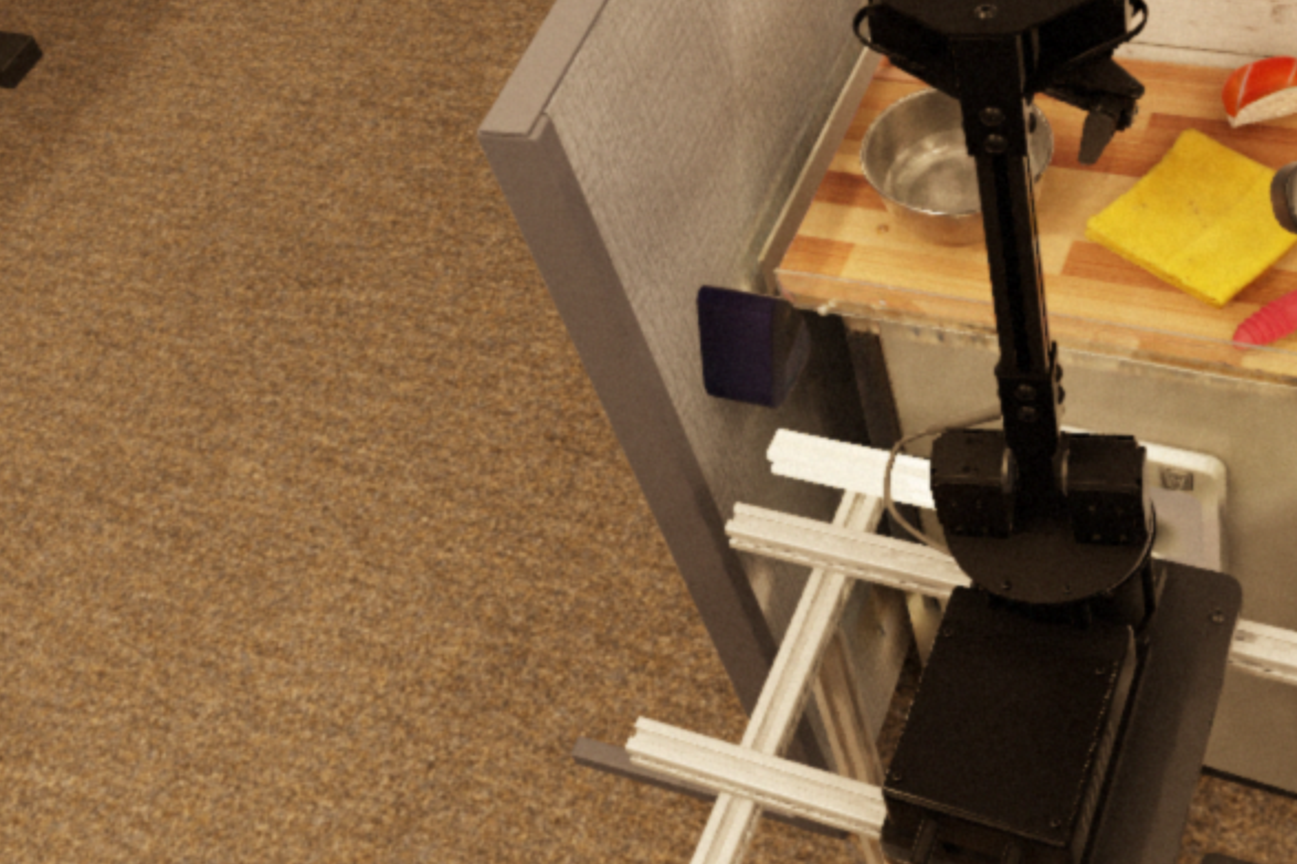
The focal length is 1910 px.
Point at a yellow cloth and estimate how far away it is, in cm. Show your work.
Location: (1189, 208)
Opposite edges: (1138, 181), (1281, 259)
Size in pixels = sqrt((1281 - 1138)^2 + (259 - 181)^2) = 163 px
Real size ≈ 10.1 cm
Distance from the camera = focal length * real size / size in pixels = 1910 * 10.1 / 163 = 118.3 cm
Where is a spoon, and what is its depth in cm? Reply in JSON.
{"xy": [1289, 312], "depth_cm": 108.8}
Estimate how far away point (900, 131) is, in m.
1.251
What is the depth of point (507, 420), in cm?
190.8
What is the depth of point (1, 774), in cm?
176.9
